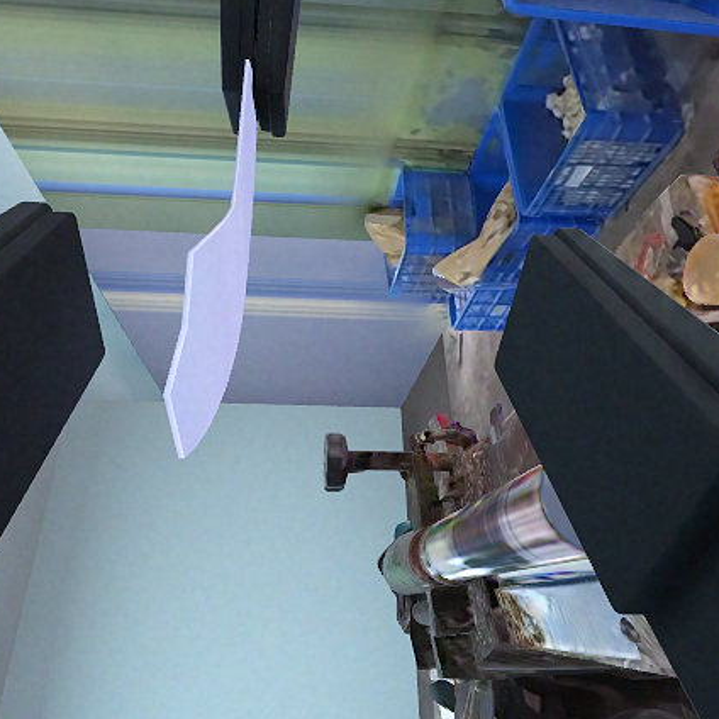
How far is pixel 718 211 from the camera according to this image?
93.5 cm

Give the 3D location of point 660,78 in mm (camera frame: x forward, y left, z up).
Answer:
(1524, -853, 799)

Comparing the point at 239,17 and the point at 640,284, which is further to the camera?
the point at 239,17

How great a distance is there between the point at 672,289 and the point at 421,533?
0.875 metres

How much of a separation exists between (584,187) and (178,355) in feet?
6.002

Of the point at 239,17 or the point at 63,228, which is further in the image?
the point at 239,17

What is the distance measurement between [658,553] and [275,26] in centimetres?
13.4

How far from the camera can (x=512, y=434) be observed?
0.302m

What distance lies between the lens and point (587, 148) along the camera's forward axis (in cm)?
150.6

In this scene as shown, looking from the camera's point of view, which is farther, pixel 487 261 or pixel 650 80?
pixel 487 261

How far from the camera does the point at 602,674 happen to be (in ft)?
1.204

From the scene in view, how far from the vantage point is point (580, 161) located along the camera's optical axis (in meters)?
1.554

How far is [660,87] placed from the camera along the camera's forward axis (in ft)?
4.933

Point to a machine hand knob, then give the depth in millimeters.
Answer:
(339, 455), 373 millimeters

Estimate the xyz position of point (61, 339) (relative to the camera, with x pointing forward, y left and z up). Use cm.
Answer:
(6.2, 3.7, 0.2)

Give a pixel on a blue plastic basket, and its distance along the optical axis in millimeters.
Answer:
(602, 163), 1566 millimeters

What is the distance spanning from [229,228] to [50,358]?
47mm

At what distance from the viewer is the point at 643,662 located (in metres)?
0.210

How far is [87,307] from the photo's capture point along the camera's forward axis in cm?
6.9
